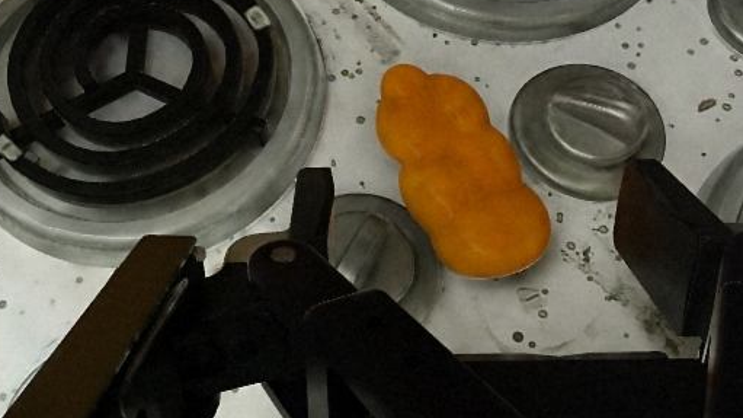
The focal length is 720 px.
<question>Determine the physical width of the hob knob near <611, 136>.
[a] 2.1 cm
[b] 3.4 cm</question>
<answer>b</answer>
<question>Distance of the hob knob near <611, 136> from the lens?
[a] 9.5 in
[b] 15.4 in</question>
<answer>a</answer>
